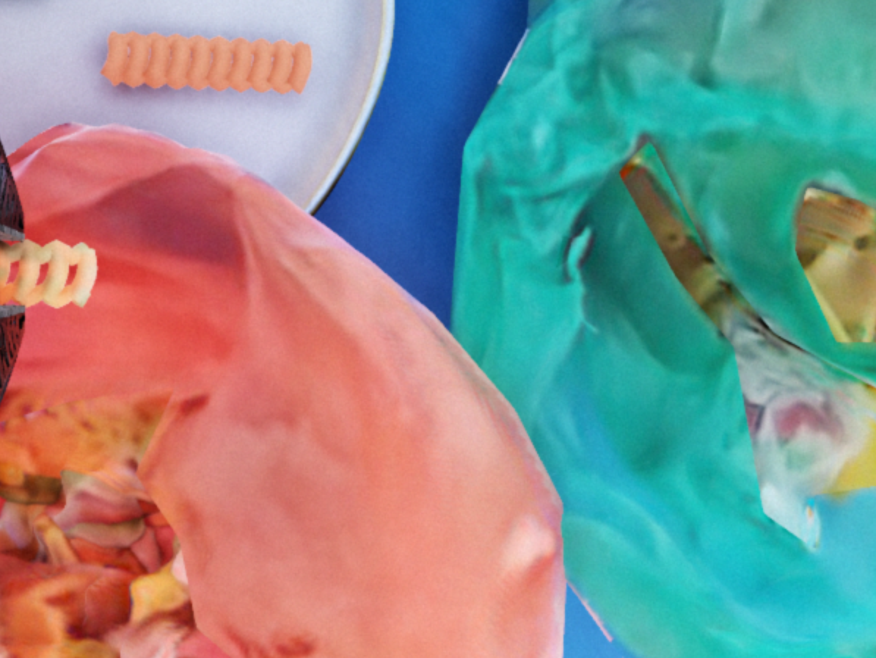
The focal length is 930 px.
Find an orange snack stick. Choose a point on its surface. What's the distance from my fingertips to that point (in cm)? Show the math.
Where the fingertips would meet: pixel (4, 272), depth ≈ 19.6 cm
Orange snack stick: pixel (223, 74), depth ≈ 26.2 cm
Forward = object depth − fingertip depth = 26.2 − 19.6 = 6.6 cm
Right of the fingertips ≈ 3.9 cm
Down from the fingertips ≈ -6.3 cm
Straight-line distance = √(forward² + right² + down²) = √(6.6² + 3.9² + (-6.3)²) = 9.9 cm
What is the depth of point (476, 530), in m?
0.212
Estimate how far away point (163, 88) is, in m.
0.265
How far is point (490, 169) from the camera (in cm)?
26.9
